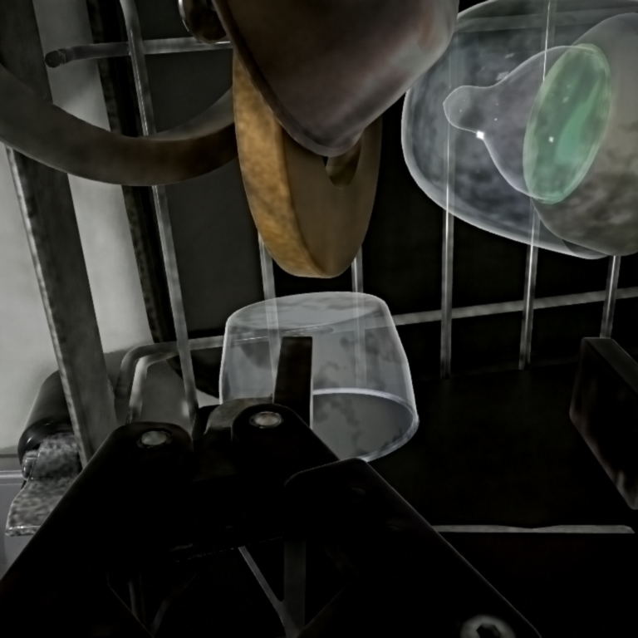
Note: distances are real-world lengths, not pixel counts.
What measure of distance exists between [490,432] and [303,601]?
13.4 centimetres

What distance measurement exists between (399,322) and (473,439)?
0.159 ft

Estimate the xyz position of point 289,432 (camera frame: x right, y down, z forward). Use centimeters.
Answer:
(-0.5, 1.9, 11.5)

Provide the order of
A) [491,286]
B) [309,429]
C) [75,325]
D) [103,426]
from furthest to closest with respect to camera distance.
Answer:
[491,286]
[103,426]
[75,325]
[309,429]

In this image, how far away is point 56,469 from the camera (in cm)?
24.7

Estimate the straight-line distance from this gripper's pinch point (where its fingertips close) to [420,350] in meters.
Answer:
0.141

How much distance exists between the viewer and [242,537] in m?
0.119

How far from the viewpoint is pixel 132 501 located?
98mm

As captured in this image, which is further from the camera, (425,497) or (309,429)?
(425,497)

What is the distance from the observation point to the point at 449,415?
9.14 inches

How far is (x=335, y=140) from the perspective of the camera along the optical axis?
15.5 centimetres

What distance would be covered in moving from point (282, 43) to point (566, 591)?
9.3 cm

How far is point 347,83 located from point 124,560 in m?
0.092

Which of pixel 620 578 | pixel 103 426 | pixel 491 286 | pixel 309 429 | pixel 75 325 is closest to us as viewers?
pixel 620 578

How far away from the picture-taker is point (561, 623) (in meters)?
0.081

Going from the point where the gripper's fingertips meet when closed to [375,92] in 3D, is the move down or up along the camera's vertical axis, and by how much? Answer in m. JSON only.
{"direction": "up", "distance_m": 0.056}

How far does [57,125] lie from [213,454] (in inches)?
2.49

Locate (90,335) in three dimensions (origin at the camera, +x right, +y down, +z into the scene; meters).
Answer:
(-0.066, 0.005, 0.203)

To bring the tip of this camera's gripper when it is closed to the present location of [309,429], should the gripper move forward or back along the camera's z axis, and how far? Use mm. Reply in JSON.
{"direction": "back", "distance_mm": 55}

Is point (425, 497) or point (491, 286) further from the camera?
point (491, 286)

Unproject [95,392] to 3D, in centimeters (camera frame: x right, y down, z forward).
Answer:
(-6.3, 2.1, 19.9)

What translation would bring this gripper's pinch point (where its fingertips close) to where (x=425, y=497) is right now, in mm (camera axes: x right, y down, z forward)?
(1, 39, 23)

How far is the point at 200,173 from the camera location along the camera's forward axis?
161 mm

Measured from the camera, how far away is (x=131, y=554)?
0.096 meters

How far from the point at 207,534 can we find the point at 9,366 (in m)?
0.208

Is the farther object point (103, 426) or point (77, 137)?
point (103, 426)

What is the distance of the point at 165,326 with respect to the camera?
287mm
